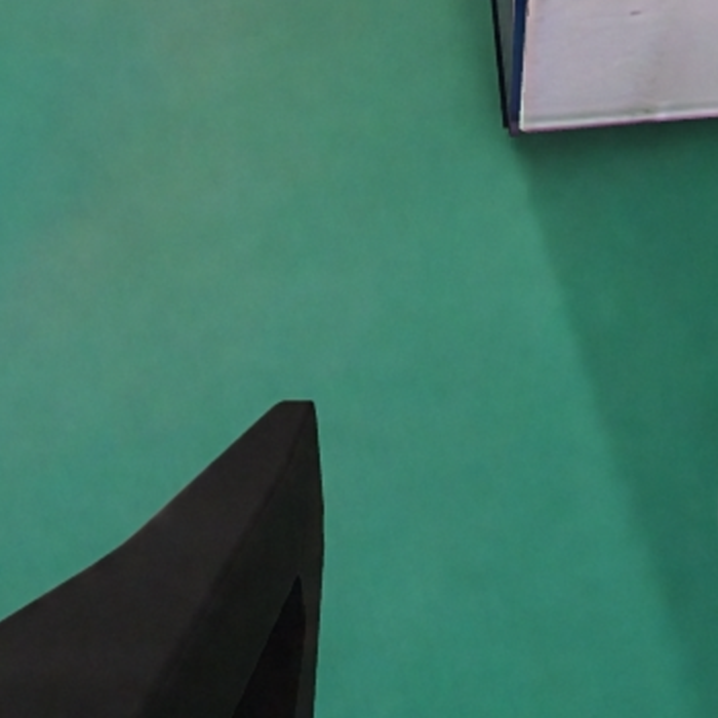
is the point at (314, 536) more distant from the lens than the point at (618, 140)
No
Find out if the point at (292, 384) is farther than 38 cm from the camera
No
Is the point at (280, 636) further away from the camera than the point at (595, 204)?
No
